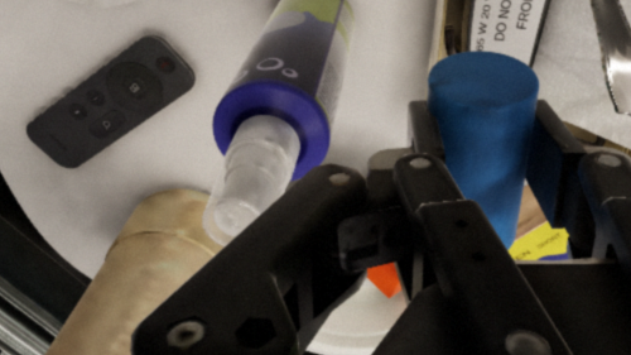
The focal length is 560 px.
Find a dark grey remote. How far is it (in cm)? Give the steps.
Pixel: (112, 86)
Opposite edges: (90, 75), (131, 130)
Size in the image = √((131 − 90)² + (130 − 75)²) = 69 px
Physical size ≈ 4.7 cm
Distance = focal length × physical size / size in the image = 560 × 4.7 / 69 = 38.1 cm
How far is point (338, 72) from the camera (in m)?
0.28
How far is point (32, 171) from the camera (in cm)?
43.5
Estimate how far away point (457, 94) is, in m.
0.15
